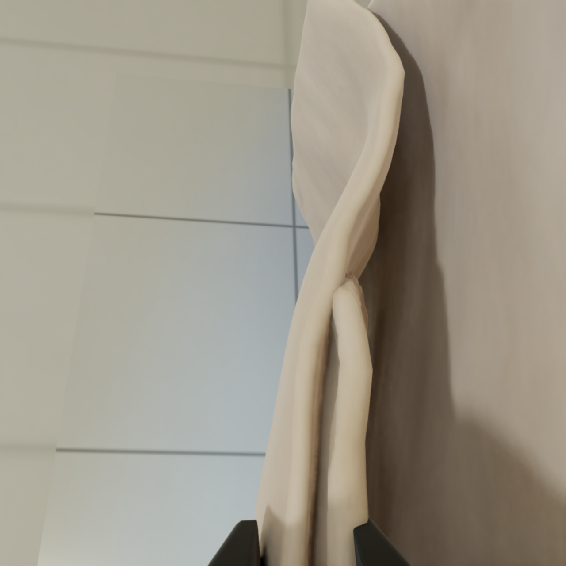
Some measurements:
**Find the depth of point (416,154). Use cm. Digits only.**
22.5

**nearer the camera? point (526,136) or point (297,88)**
point (526,136)

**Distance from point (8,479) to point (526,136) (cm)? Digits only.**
54.4

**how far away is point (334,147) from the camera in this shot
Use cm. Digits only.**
27.7

